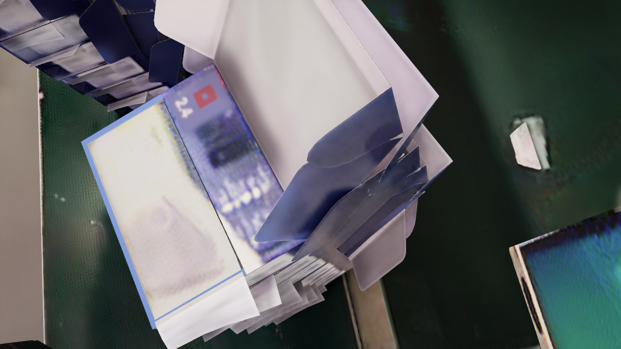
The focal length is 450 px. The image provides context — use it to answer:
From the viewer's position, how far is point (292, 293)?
0.33m

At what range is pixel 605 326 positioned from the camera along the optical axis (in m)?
0.27

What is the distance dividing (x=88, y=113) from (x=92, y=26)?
0.25 m

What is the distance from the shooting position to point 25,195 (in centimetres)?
149.7

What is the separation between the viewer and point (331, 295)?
522 millimetres

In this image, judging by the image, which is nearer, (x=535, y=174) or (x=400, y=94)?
(x=400, y=94)

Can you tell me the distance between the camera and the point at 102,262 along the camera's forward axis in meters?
0.59

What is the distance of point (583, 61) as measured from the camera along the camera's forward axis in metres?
0.54

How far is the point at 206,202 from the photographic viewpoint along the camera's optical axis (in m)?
0.27

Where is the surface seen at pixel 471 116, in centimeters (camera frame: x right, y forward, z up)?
(19.8, 55.0, 7.2)

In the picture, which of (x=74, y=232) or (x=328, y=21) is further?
(x=74, y=232)

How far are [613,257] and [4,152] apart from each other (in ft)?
5.93

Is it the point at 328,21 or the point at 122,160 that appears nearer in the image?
the point at 328,21

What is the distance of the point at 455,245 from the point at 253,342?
26.1 cm

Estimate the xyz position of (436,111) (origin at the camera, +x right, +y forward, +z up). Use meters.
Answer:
(0.158, 0.560, 0.079)

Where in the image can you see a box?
(68,67)

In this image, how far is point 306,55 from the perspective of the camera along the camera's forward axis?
20.9cm

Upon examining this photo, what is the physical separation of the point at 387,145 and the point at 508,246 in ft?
1.28
